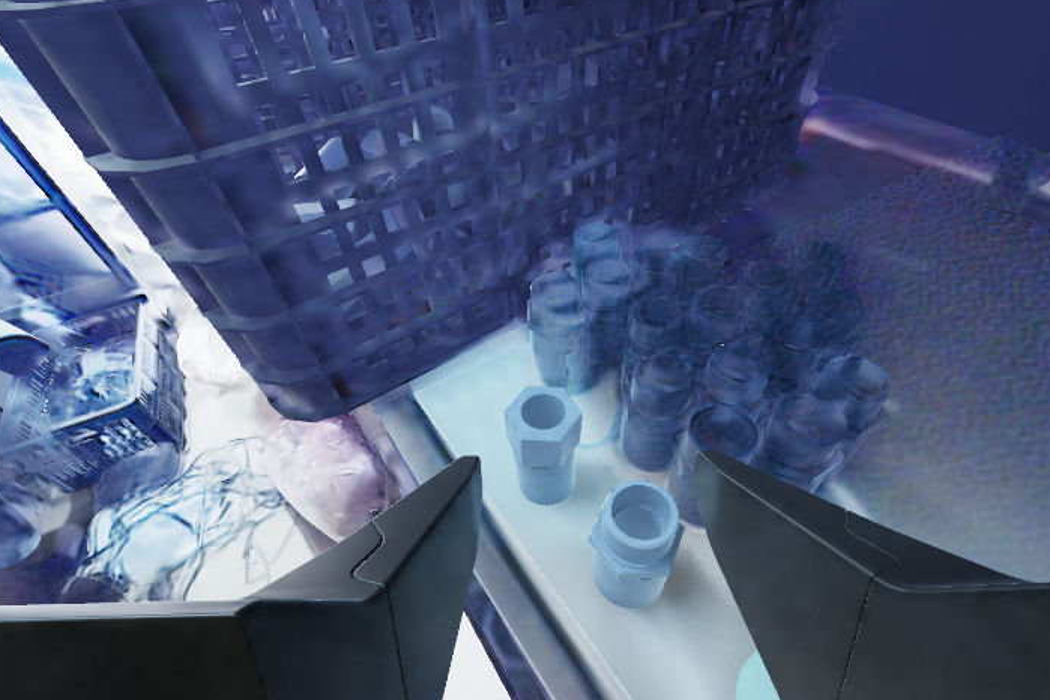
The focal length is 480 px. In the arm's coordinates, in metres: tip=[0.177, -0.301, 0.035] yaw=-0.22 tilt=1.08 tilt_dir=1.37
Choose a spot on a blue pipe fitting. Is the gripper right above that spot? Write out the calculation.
Blue pipe fitting: pixel (646, 517)
Going straight down, the gripper lands at: (582, 621)
Gap right in the image: about 0.027 m
Gap up in the image: about 0.031 m
Image right, in the arm's axes = (cos(yaw), sin(yaw)) = (cos(-0.22), sin(-0.22)) = (0.976, -0.218)
Image up, in the arm's axes = (-sin(yaw), cos(yaw)) = (0.218, 0.976)
Move = gap right * image right + gap up * image up = 0.027 * (0.976, -0.218) + 0.031 * (0.218, 0.976) = (0.033, 0.024) m
Goal = tip + move = (0.177, -0.301) + (0.033, 0.024) = (0.210, -0.277) m
Distance to move = sqrt(0.033^2 + 0.024^2) = 0.041 m
Lined up (within 0.02 m)? 0.041 >= 0.02, so no
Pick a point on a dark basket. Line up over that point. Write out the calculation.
Dark basket: pixel (175, 108)
Going straight down, the gripper lands at: (582, 621)
Gap right in the image: about -0.130 m
Gap up in the image: about 0.123 m
Image right, in the arm's axes = (cos(yaw), sin(yaw)) = (cos(-0.22), sin(-0.22)) = (0.976, -0.218)
Image up, in the arm's axes = (-sin(yaw), cos(yaw)) = (0.218, 0.976)
Move = gap right * image right + gap up * image up = -0.130 * (0.976, -0.218) + 0.123 * (0.218, 0.976) = (-0.100, 0.148) m
Goal = tip + move = (0.177, -0.301) + (-0.100, 0.148) = (0.077, -0.153) m
Distance to move = sqrt((-0.100)^2 + 0.148^2) = 0.179 m
Lined up already (within 0.02 m)? 0.179 >= 0.02, so no
